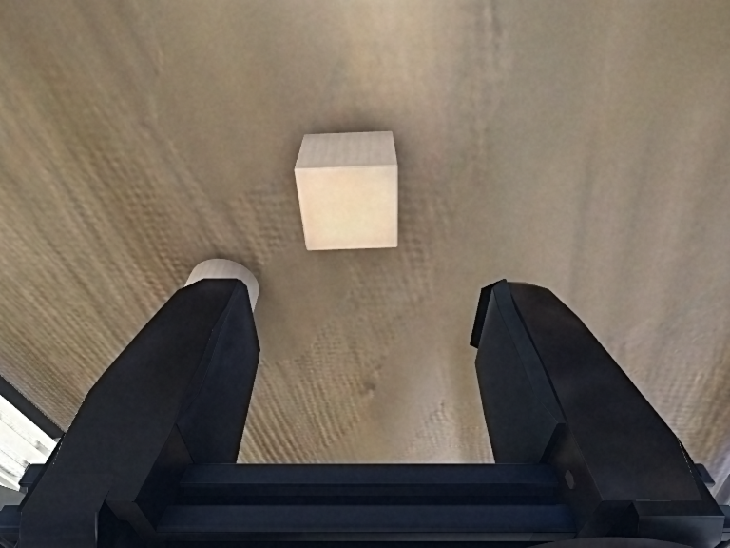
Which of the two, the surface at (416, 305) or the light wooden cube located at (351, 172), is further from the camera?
The surface at (416, 305)

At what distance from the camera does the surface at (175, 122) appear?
Around 146 mm

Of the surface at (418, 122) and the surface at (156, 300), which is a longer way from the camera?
The surface at (156, 300)

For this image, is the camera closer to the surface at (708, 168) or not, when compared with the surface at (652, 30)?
No

